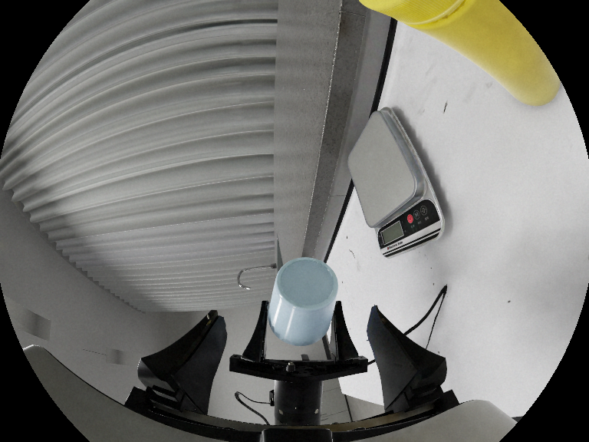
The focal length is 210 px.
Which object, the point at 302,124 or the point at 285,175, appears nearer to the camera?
the point at 302,124

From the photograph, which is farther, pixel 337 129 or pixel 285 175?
pixel 285 175

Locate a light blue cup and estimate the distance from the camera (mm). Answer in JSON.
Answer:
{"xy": [304, 286], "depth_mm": 171}

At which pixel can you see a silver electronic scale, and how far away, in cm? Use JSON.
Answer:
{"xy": [387, 184], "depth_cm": 26.0}

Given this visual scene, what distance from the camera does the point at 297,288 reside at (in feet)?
0.556

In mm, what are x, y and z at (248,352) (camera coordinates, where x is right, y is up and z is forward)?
(-49, -139, 186)

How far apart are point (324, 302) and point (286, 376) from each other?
0.101m

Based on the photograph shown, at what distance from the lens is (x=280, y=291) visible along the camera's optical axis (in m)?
0.165

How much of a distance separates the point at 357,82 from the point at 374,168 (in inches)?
5.66

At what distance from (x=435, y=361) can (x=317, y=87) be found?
0.378 m

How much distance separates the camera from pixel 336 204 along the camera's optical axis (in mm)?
492

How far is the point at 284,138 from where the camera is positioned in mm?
674

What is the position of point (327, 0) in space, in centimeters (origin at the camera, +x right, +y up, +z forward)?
(4.9, 32.7, 17.9)

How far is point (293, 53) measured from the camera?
405mm

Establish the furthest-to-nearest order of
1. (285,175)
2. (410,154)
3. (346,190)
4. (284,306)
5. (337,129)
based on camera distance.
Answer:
(285,175), (346,190), (337,129), (410,154), (284,306)

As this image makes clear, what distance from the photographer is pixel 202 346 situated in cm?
9.4

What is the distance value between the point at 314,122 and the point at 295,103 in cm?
16.0

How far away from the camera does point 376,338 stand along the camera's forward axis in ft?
0.360

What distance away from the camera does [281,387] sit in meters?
0.174
